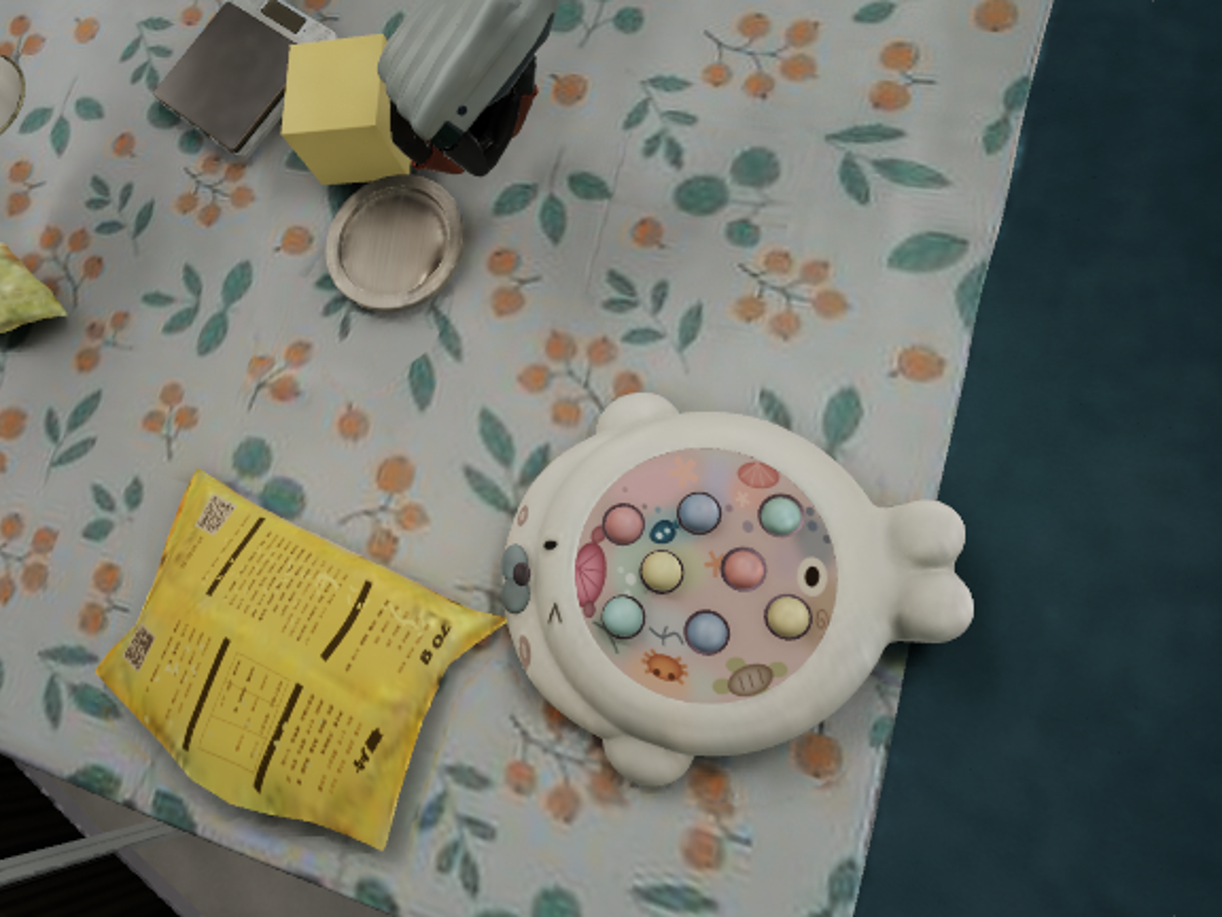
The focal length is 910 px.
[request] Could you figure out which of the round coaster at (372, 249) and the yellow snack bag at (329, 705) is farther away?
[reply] round coaster
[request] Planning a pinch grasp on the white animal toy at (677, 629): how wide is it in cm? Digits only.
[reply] 21.7
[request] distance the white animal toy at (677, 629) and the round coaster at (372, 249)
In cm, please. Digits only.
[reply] 34.5
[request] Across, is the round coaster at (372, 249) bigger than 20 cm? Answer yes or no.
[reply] No.
